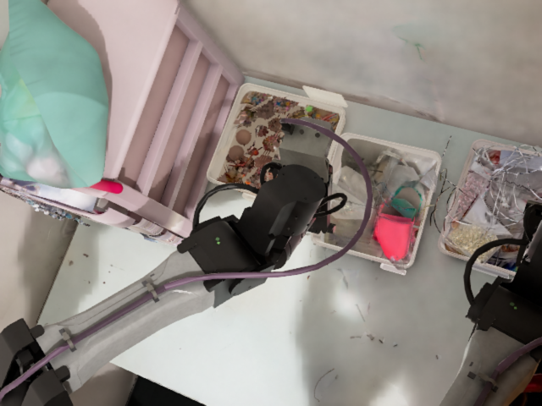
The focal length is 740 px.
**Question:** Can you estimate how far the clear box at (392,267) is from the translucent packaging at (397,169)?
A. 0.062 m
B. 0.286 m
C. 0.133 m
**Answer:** C.

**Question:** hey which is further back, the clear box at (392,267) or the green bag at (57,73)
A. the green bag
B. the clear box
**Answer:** B.

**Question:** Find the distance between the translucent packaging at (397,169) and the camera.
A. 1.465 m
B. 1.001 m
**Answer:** B.

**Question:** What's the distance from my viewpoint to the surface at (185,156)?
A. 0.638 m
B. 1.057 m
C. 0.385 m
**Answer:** B.

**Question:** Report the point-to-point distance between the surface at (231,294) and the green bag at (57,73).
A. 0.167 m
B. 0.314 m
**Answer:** B.

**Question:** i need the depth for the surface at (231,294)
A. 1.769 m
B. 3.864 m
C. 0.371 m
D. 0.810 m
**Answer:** D.

